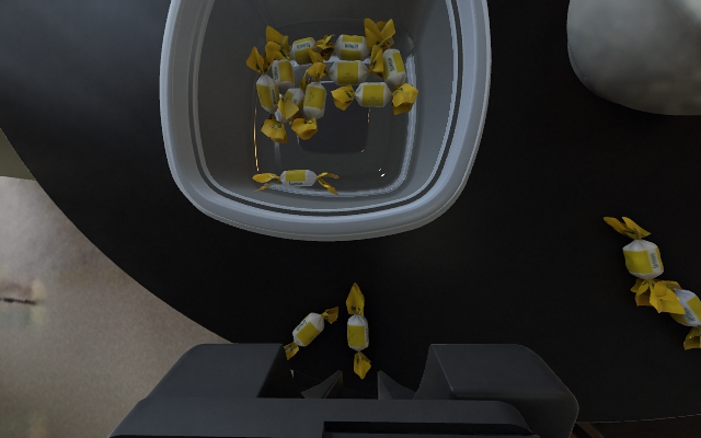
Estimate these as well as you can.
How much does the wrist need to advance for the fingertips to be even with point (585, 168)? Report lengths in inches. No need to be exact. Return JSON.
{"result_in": 3}
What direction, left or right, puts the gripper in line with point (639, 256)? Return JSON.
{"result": "right"}
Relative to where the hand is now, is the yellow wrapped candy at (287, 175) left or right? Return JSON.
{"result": "left"}
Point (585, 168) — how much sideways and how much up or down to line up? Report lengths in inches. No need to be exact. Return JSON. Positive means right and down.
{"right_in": 6, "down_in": -5}
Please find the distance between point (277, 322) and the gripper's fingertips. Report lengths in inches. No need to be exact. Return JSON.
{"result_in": 3}
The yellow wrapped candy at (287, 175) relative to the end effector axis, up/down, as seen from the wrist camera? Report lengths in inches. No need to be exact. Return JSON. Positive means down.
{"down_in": -4}
